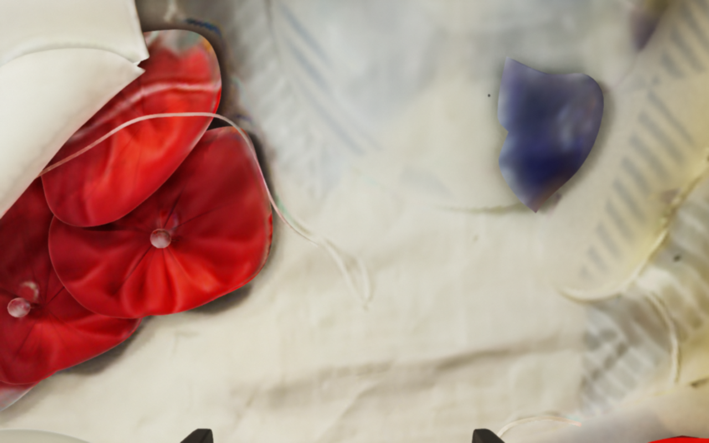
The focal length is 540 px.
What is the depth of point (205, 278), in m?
0.17
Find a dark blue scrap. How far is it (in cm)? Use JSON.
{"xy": [553, 124], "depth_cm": 17.0}
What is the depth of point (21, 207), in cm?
17.2
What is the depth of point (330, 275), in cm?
18.4
